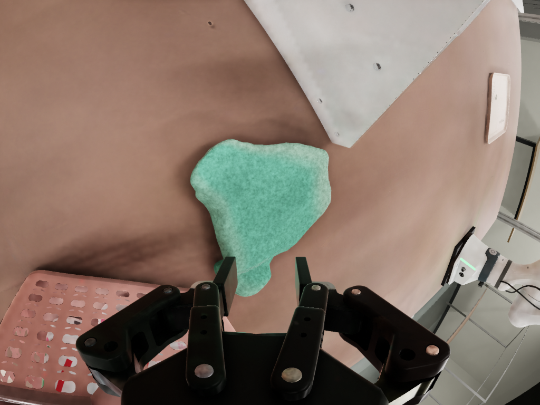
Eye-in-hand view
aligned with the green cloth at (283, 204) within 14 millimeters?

no

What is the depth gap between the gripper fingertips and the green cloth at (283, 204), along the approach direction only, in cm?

Looks like 10.0 centimeters.

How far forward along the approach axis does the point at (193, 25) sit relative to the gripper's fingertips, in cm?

4.8 centimeters from the fingertips.

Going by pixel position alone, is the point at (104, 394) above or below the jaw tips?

In the image, the point at (104, 394) is below the jaw tips.

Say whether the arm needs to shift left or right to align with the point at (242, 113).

The point at (242, 113)? left.

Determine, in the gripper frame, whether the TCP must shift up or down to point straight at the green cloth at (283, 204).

Move the gripper up.

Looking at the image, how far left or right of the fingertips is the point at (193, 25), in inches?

It comes to 2.5 inches to the left.

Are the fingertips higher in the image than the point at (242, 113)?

No.

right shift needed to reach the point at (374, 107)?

yes

